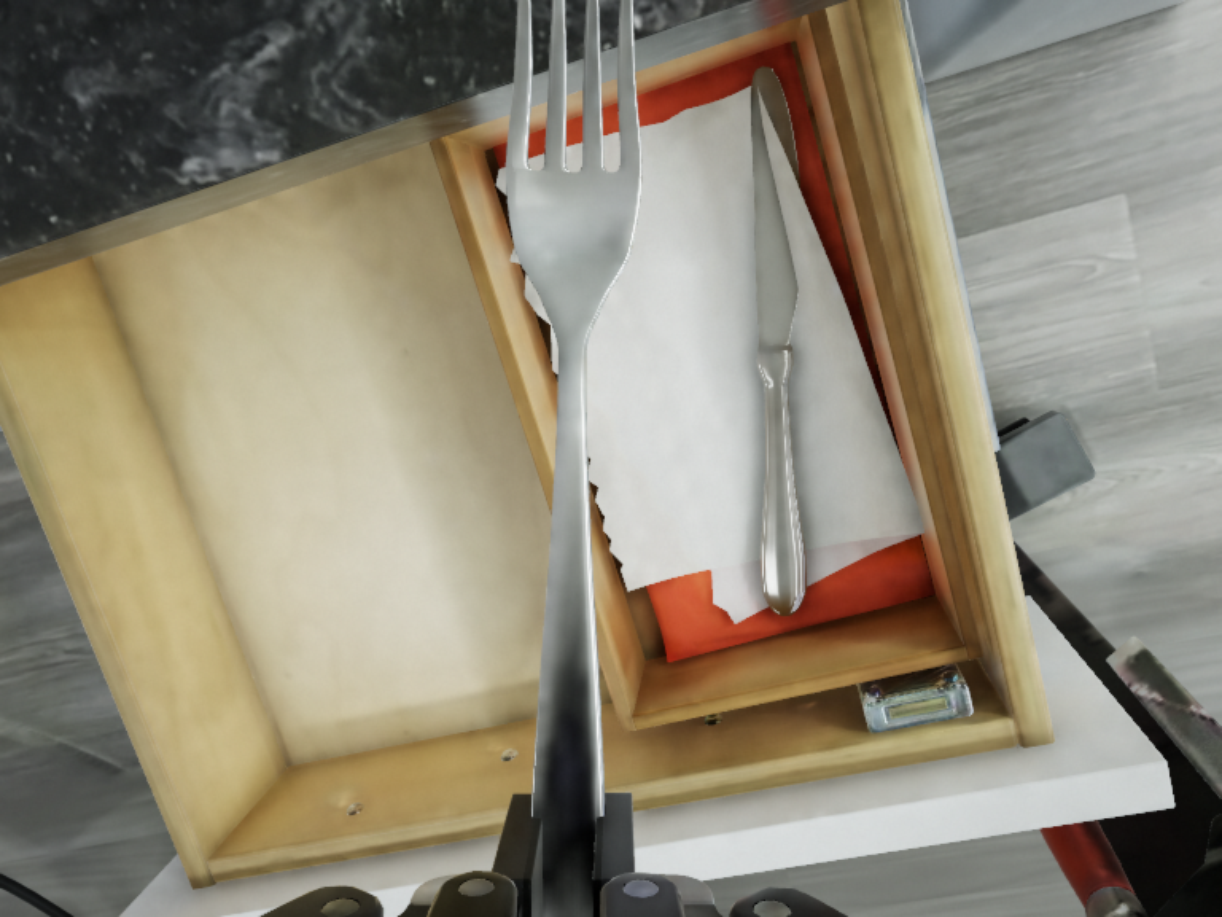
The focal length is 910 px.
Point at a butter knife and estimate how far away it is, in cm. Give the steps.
Location: (777, 274)
Endpoints: (773, 71), (785, 616)
Size in pixels = sqrt((785 - 773)^2 + (616 - 71)^2) = 545 px
Actual size: about 22.9 cm
Distance = focal length * actual size / size in pixels = 910 * 22.9 / 545 = 38.2 cm
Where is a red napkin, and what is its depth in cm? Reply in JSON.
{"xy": [678, 623], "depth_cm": 42.6}
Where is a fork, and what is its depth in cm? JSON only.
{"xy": [586, 234], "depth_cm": 18.0}
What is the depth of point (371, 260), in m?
0.418
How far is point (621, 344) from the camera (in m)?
0.398
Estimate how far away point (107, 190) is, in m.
0.270
